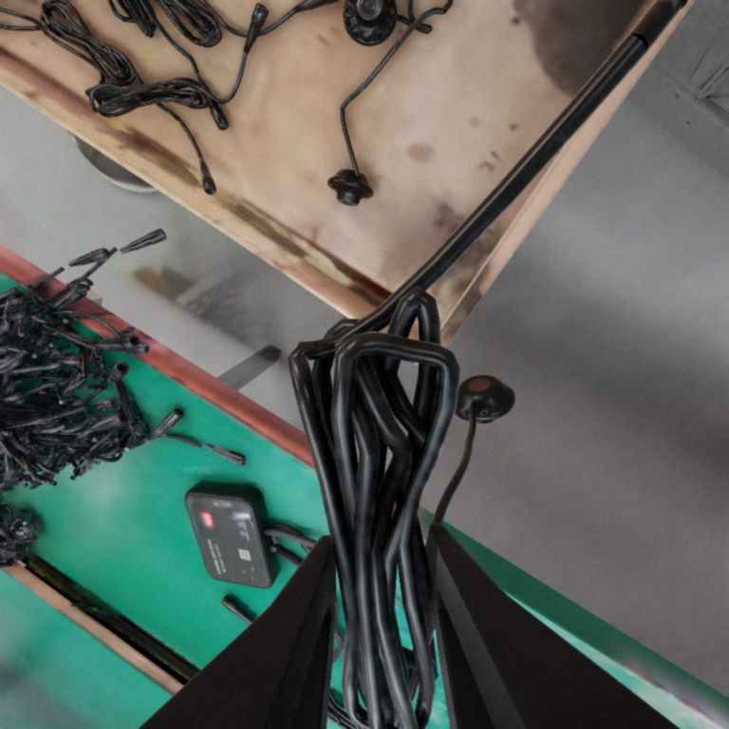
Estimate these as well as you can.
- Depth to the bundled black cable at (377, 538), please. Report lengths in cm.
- Maybe 9.3 cm.
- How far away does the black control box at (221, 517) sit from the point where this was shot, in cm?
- Close to 39.5 cm.
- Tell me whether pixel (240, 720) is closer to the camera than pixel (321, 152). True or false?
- True.
